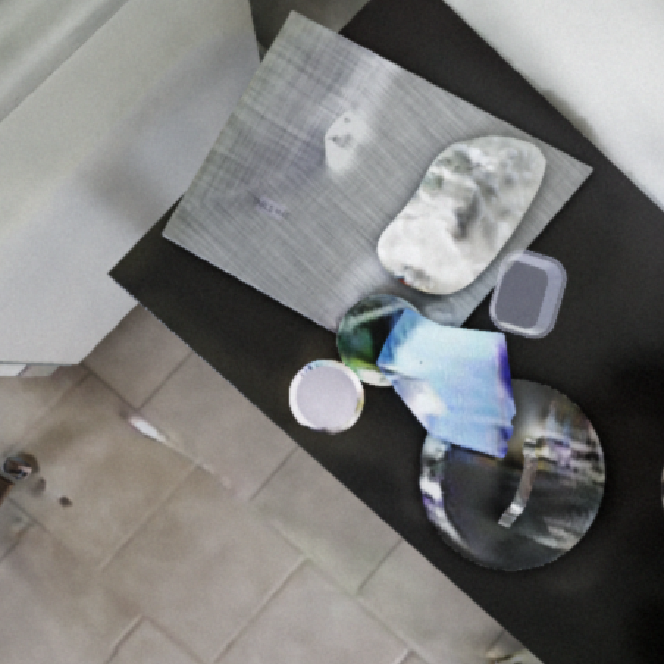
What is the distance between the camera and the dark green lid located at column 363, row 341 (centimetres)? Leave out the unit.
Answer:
80.8
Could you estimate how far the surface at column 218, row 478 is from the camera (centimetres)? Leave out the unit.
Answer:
154.3
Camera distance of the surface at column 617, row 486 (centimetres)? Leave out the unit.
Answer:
82.5
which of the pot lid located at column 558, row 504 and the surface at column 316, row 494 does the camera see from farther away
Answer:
surface at column 316, row 494
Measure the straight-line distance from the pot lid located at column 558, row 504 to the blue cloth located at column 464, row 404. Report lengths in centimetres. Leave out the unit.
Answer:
15.8
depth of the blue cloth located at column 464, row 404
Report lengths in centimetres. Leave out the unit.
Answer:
79.9
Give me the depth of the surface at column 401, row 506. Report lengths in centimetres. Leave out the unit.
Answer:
81.7
